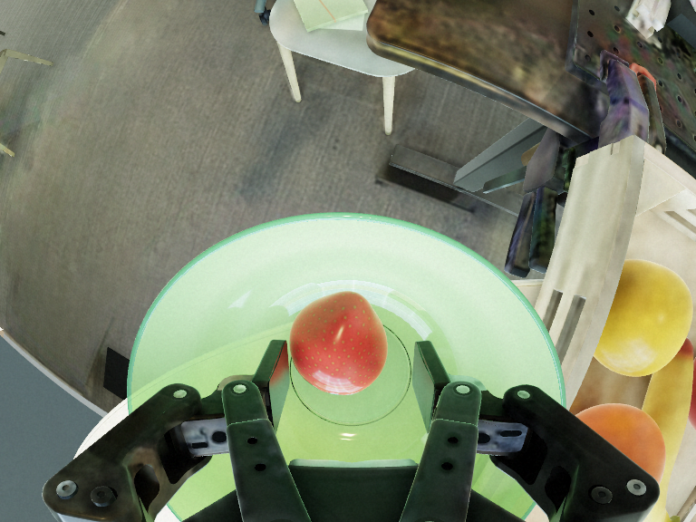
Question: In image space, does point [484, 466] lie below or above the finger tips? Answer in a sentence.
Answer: In the image, point [484, 466] is below the finger tips.

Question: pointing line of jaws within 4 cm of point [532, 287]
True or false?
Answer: false

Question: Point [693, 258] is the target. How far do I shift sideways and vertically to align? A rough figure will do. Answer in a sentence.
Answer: Move the gripper 23 cm to the right and 4 cm up.

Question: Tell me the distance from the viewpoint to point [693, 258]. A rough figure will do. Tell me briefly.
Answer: 16 cm, roughly.

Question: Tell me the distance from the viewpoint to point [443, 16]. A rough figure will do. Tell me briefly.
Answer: Close to 20 cm.

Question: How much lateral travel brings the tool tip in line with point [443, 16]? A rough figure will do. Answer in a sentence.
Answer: It's 7 cm to the right.

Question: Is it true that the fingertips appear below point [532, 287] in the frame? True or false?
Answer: True.

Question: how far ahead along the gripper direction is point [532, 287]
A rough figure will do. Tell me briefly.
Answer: Around 3 cm to go.

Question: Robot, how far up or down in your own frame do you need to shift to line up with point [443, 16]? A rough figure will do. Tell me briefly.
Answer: 20 cm up.

